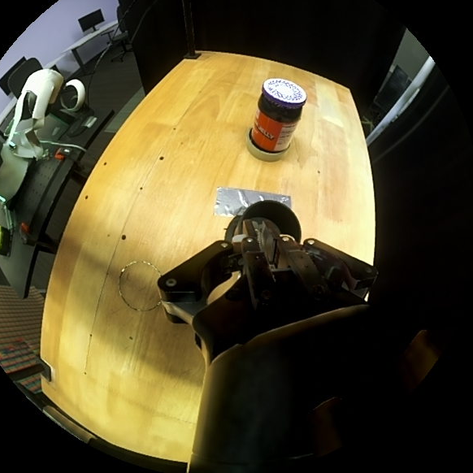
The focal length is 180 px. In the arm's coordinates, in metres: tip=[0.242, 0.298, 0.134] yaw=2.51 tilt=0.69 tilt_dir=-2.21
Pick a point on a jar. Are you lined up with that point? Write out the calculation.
Jar: pixel (271, 115)
Where the gripper would land if it went straight down: (243, 245)
Offset right in the image ≈ 0.036 m
Offset up in the image ≈ 0.163 m
Image right, in the arm's axes = (cos(yaw), sin(yaw)) = (cos(2.51), sin(2.51)) = (-0.807, 0.590)
Image up, in the arm's axes = (-sin(yaw), cos(yaw)) = (-0.590, -0.807)
Move = offset right × image right + offset up × image up = 0.036 × (-0.807, 0.590) + 0.163 × (-0.590, -0.807) = (-0.125, -0.110) m
New position = tip + move = (0.242, 0.298) + (-0.125, -0.110) = (0.117, 0.188) m
Distance to move = √((-0.125)² + (-0.110)²) = 0.167 m
Lined up (within 0.02 m)? 0.167 ≥ 0.02, so no
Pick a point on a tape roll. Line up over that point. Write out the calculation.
Tape roll: pixel (282, 154)
Where the gripper would land if it went straight down: (243, 245)
Offset right in the image ≈ 0.074 m
Offset up in the image ≈ 0.156 m
Image right, in the arm's axes = (cos(yaw), sin(yaw)) = (cos(2.51), sin(2.51)) = (-0.807, 0.590)
Image up, in the arm's axes = (-sin(yaw), cos(yaw)) = (-0.590, -0.807)
Move = offset right × image right + offset up × image up = 0.074 × (-0.807, 0.590) + 0.156 × (-0.590, -0.807) = (-0.152, -0.082) m
New position = tip + move = (0.242, 0.298) + (-0.152, -0.082) = (0.090, 0.216) m
Distance to move = √((-0.152)² + (-0.082)²) = 0.173 m
Lined up already (within 0.02 m)? 0.173 ≥ 0.02, so no
